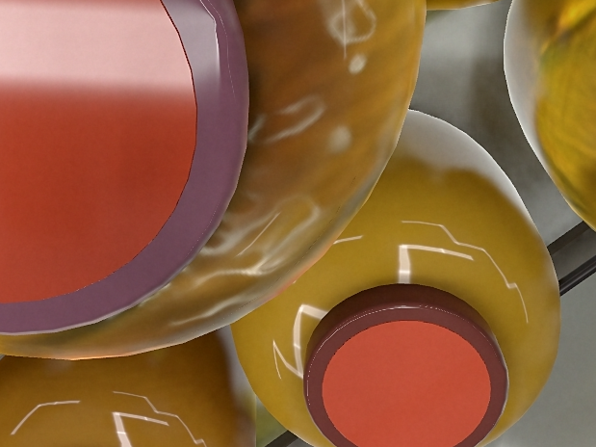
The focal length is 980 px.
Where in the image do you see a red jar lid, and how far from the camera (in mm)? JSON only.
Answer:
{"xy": [360, 385], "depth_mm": 335}

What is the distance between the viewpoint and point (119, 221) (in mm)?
136

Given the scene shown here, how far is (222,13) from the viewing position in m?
0.125

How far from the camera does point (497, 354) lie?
0.330 metres

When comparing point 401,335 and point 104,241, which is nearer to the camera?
point 104,241

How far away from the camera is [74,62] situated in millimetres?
126

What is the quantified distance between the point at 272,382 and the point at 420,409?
5.5cm

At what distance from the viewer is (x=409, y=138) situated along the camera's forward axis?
374 mm

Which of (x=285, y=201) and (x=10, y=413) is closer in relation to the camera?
(x=285, y=201)

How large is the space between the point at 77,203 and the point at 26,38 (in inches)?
0.94

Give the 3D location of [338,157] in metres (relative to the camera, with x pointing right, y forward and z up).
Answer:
(0.006, 0.155, 0.010)

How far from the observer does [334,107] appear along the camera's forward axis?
0.149m

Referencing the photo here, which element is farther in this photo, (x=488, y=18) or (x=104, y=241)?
(x=488, y=18)

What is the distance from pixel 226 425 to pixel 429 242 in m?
0.117

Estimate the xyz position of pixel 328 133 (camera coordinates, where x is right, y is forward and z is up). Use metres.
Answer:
(0.005, 0.151, 0.014)

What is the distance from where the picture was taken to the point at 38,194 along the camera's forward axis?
13.4 centimetres

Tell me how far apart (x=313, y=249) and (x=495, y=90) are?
0.912 feet

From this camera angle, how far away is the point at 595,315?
47.2 centimetres
